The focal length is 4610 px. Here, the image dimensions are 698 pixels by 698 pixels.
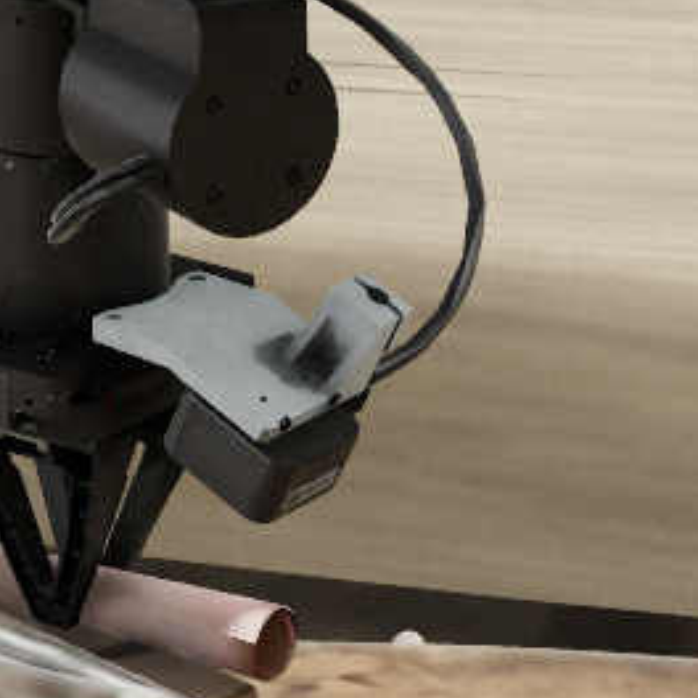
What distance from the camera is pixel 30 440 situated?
1.360 m

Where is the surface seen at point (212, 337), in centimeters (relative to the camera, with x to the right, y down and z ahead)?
(-3.9, -0.3, 133.3)

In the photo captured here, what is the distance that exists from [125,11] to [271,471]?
138mm

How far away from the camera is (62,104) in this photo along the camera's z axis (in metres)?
1.299

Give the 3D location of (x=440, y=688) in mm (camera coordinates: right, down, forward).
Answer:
(28, 104, 1408)

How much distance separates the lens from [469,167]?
144.9 centimetres

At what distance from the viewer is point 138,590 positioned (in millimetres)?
1391

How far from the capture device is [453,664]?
4.668 feet

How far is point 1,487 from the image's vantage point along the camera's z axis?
1391 mm

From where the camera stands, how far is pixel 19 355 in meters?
1.338

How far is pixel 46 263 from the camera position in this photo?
1.342 metres

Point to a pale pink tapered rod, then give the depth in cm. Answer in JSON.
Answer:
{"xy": [233, 627], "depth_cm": 136.8}
